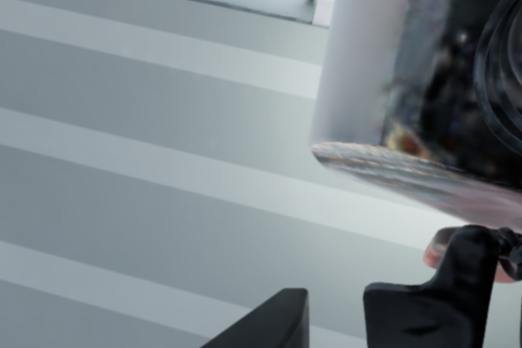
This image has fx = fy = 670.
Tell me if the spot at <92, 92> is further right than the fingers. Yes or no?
no
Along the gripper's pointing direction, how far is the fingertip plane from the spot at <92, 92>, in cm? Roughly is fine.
21cm
